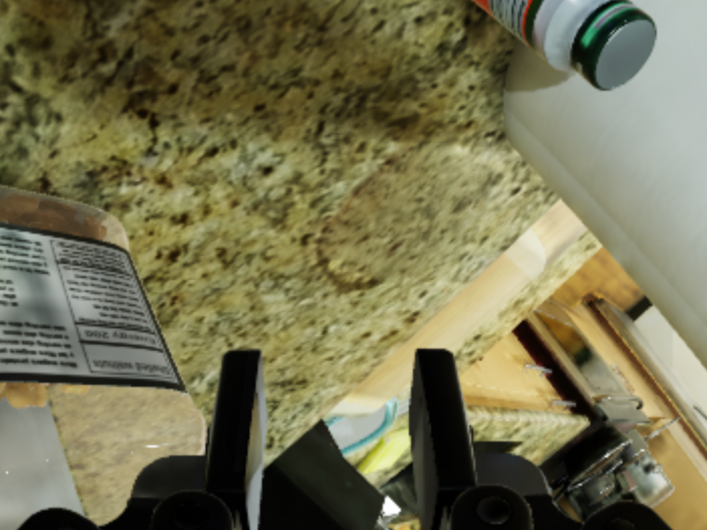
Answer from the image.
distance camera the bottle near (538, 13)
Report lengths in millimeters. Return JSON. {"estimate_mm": 267}
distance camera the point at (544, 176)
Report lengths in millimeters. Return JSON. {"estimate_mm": 426}
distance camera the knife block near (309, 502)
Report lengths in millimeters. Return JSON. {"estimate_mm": 720}
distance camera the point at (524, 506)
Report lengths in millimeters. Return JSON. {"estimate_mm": 94}
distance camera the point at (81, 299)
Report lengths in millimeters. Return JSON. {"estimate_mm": 261}
